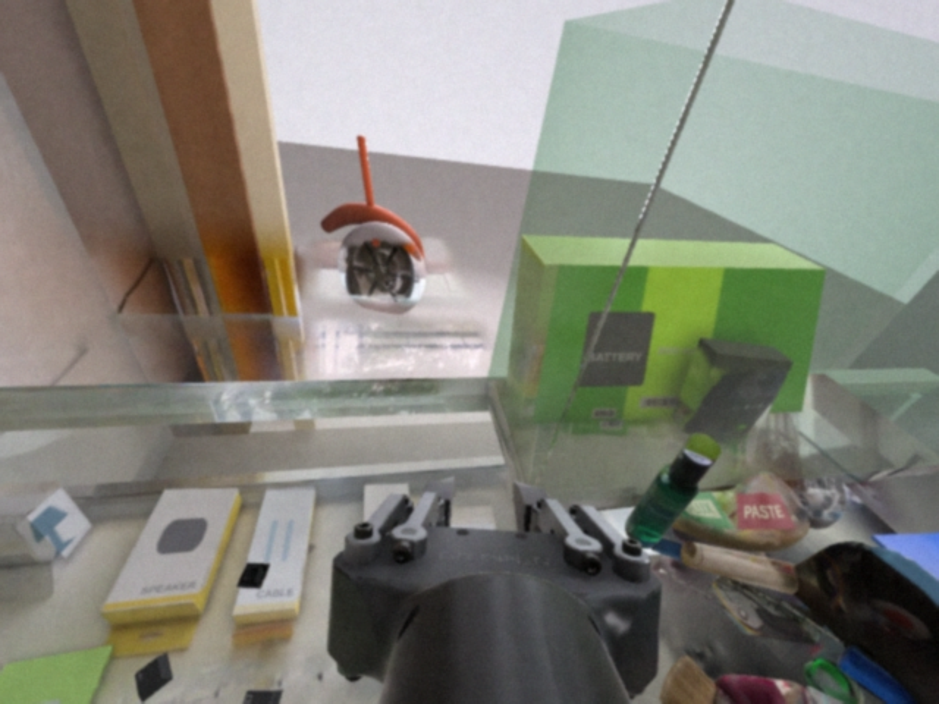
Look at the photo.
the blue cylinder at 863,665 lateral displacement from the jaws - right: 11.2 in
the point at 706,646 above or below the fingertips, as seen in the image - below
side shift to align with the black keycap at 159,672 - left: 8.0 in
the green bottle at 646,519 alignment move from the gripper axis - right: 5.9 in, down: 2.8 in
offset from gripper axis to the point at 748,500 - right: 10.8 in, down: 2.8 in
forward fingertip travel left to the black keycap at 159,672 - 0.7 in
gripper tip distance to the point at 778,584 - 11.7 in
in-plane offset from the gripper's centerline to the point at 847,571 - right: 11.8 in, down: 3.9 in
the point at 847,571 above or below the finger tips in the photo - below
